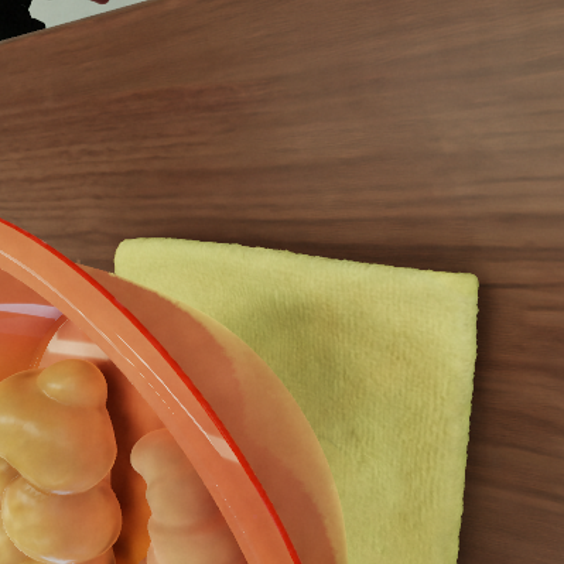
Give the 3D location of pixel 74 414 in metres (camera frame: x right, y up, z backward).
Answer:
(-0.050, -0.035, -0.116)

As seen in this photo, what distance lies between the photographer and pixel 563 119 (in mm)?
104

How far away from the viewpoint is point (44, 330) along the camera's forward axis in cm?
14.1

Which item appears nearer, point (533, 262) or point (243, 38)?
point (533, 262)

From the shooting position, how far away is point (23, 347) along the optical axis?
0.144m

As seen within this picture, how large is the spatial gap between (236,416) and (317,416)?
0.295ft

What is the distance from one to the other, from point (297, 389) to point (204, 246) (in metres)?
0.065

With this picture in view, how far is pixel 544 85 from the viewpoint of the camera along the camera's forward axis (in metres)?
0.106

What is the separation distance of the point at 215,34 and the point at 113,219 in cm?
9.4

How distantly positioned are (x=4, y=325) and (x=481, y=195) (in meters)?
0.148

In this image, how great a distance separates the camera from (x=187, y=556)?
0.087 metres

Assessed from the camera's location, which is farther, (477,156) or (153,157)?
(153,157)

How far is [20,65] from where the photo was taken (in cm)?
23.4

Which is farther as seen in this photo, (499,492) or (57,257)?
(499,492)

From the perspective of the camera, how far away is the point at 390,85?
133mm

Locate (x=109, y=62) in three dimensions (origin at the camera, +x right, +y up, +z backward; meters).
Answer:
(-0.066, 0.092, -0.202)

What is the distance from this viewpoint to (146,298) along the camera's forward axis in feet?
0.267
